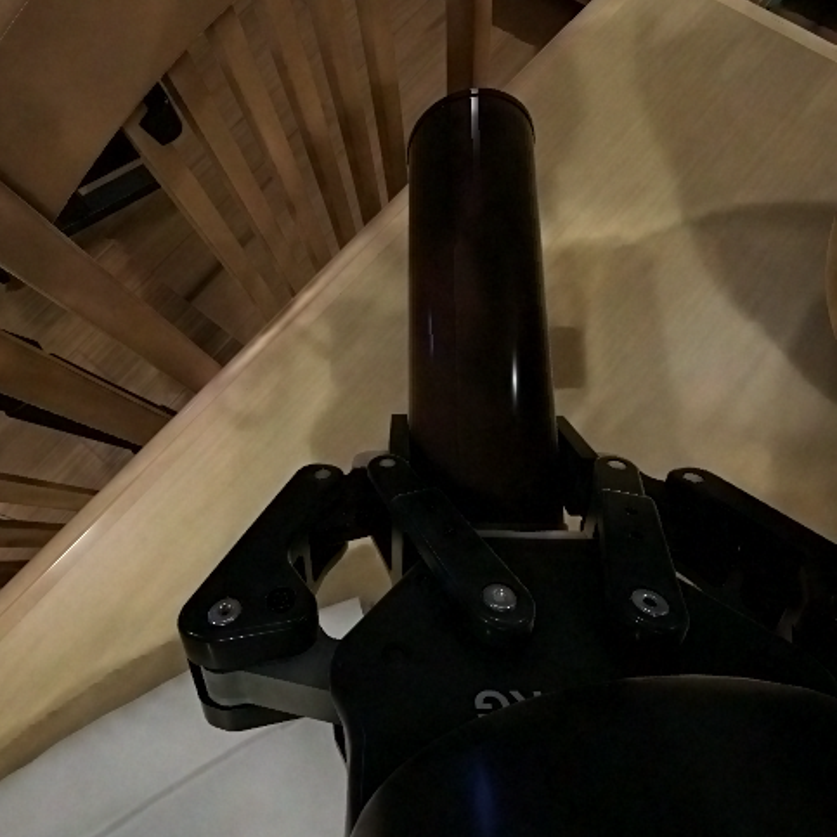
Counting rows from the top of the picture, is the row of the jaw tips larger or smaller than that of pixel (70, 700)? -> smaller
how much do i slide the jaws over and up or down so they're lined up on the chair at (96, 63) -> left by 7.6 in and up by 6.2 in
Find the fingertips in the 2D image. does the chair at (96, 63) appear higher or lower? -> higher
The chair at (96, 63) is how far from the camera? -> 8.7 in
